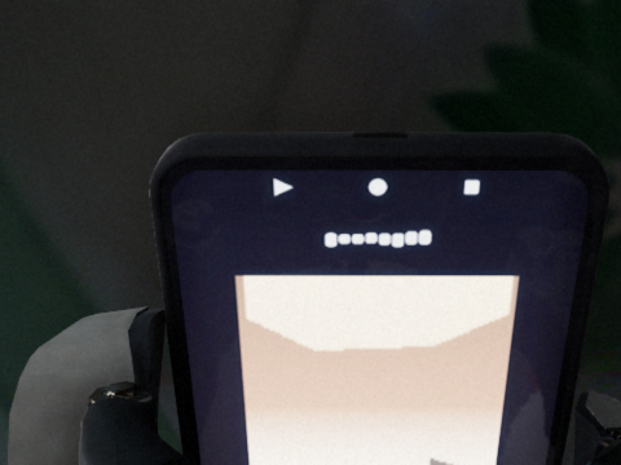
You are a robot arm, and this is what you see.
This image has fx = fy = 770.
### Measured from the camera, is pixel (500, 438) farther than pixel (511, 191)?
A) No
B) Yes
B) Yes

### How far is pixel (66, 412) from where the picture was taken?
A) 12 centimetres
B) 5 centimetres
A) 12 centimetres

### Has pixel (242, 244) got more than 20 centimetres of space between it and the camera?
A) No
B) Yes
A) No

